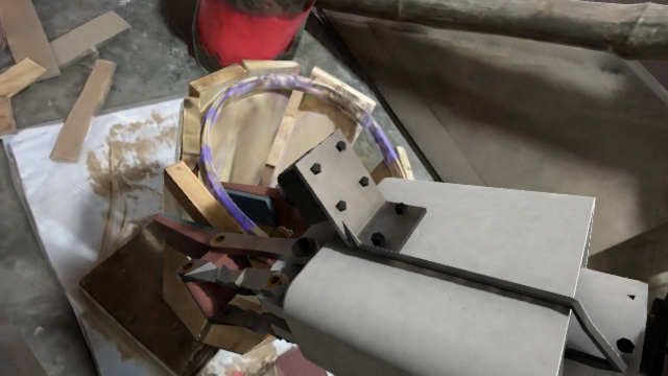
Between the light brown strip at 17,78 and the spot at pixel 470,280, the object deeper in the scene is the light brown strip at 17,78.
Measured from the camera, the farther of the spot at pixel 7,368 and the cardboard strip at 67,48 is the cardboard strip at 67,48.
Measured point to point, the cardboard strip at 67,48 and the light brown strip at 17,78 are 94 mm apart.
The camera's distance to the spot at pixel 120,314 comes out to 399 mm.
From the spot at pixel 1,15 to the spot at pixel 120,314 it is 551 mm.
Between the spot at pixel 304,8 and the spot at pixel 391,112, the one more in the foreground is the spot at pixel 304,8.
